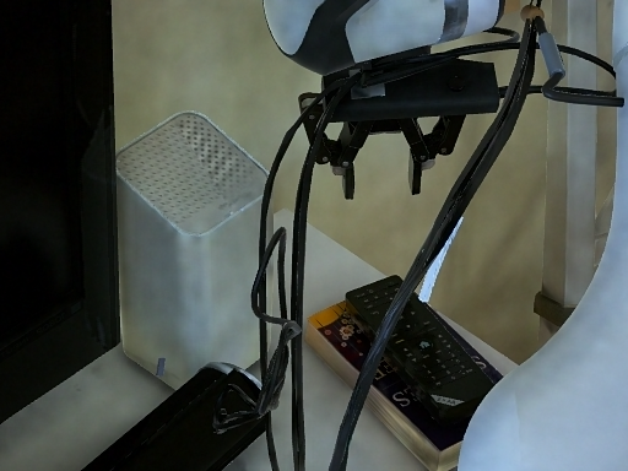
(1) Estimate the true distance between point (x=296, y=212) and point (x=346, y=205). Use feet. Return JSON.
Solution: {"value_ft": 1.8}
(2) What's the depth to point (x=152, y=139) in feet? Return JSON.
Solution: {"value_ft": 4.9}
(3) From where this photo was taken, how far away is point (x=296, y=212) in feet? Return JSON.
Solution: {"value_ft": 4.5}
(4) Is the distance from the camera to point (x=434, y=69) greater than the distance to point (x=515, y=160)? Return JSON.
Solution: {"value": false}
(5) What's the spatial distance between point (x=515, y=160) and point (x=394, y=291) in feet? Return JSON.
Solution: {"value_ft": 1.7}
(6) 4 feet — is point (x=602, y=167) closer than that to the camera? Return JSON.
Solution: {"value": false}
